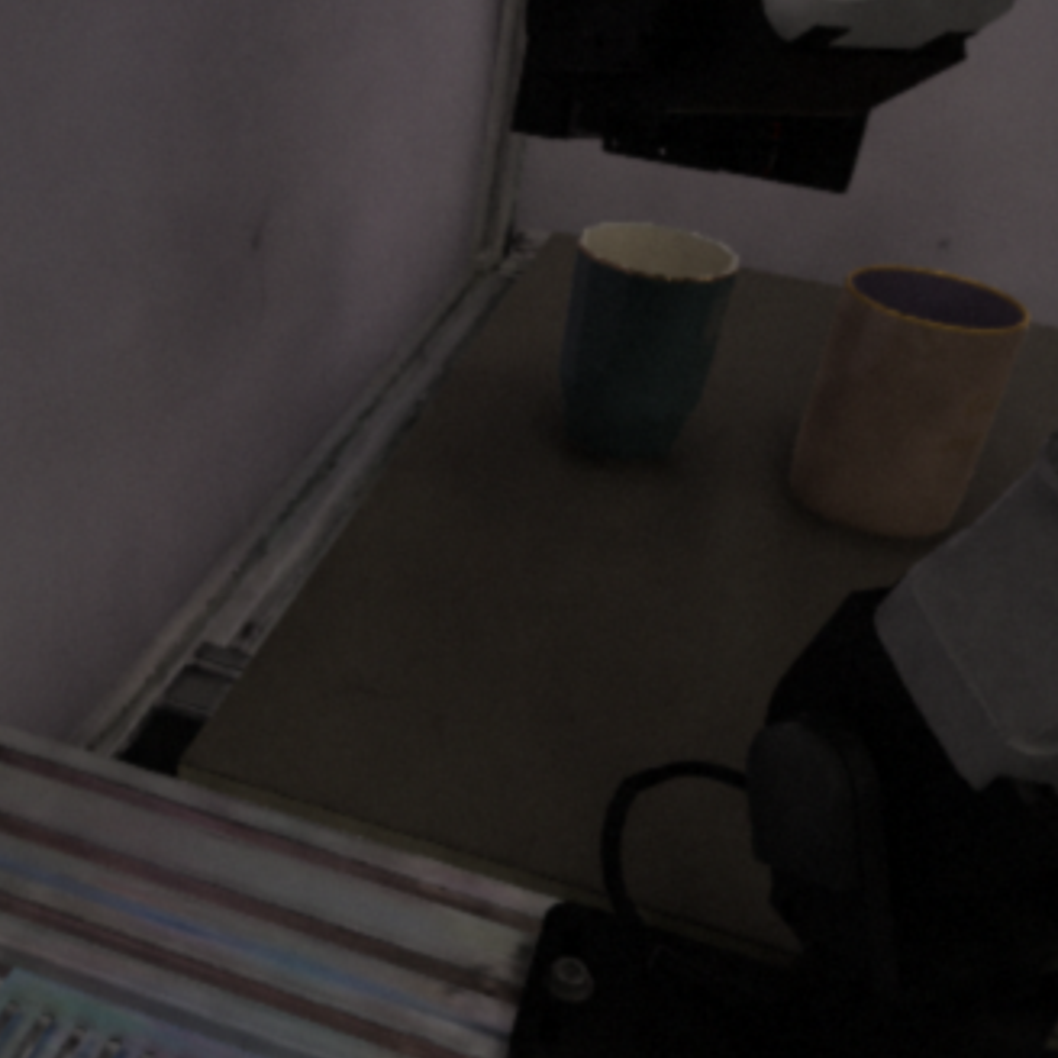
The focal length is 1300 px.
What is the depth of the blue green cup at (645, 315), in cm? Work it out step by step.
Physical size ≈ 13.2 cm
Edge pixels: (617, 460), (664, 225)
Apparent size = √((664 - 617)² + (460 - 225)²) = 240 px
Distance = focal length × physical size / apparent size = 1300 × 13.2 / 240 = 71.5 cm
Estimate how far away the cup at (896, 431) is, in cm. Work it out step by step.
Physical size ≈ 14.1 cm
Edge pixels: (866, 531), (945, 274)
Apparent size = √((945 - 866)² + (531 - 274)²) = 269 px
Distance = focal length × physical size / apparent size = 1300 × 14.1 / 269 = 68.1 cm
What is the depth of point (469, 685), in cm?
53.0
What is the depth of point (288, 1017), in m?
0.384
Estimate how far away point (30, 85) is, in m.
0.426
